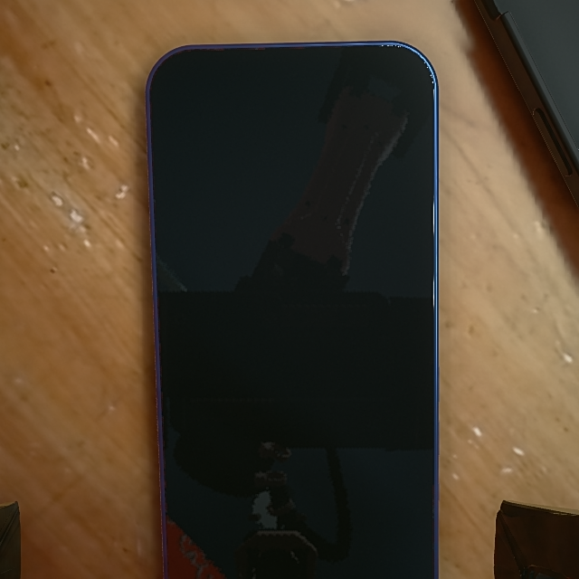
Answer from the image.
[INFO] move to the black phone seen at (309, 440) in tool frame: 0.011 metres right; 0.008 metres up; 0.037 metres forward
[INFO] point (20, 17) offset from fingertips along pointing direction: 0.044 metres
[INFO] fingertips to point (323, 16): 0.124 metres
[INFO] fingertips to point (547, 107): 0.066 metres right; 0.090 metres up; 0.031 metres forward
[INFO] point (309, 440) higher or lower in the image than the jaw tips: higher
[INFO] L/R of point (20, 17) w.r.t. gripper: left
